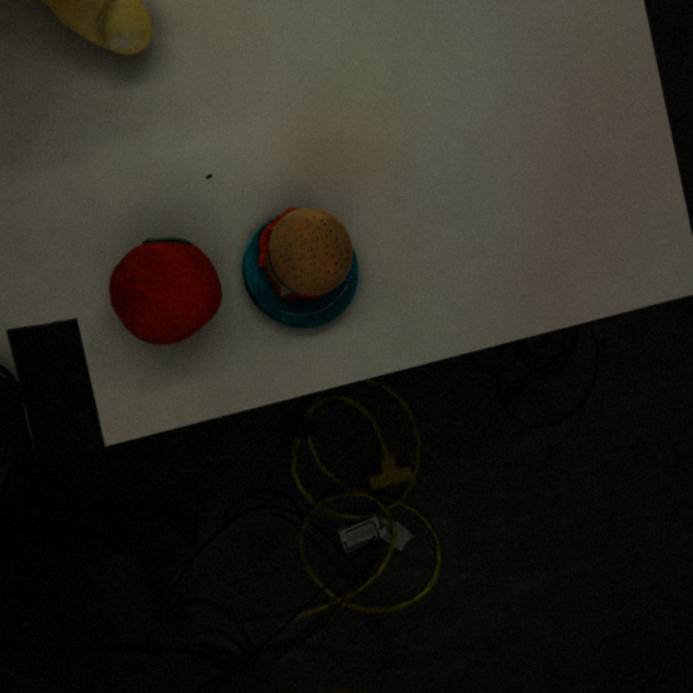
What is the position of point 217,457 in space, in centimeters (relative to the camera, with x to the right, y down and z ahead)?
(-27.7, 24.0, 122.9)

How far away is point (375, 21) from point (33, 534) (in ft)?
3.292

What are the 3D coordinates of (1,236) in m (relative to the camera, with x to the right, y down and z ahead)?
(-0.268, -0.085, 0.444)

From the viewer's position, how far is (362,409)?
1295mm

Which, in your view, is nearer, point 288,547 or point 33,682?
point 33,682

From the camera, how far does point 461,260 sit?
53.7cm

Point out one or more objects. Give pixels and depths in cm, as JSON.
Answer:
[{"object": "toy hamburger", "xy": [303, 268], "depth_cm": 43.2}, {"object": "cords", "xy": [220, 661], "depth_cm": 64.5}]

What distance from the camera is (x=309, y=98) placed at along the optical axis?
1.648 ft

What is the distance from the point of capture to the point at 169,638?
120.4 cm

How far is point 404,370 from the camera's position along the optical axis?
1.331 m

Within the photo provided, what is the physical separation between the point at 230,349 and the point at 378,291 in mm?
141

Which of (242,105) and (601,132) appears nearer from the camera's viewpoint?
(242,105)

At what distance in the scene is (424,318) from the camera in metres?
0.528

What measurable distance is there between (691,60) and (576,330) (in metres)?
0.811

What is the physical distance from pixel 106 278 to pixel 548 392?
1.197m

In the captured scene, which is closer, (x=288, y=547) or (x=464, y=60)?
(x=464, y=60)

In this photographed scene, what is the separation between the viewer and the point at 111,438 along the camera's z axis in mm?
463

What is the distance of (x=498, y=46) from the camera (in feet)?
1.793
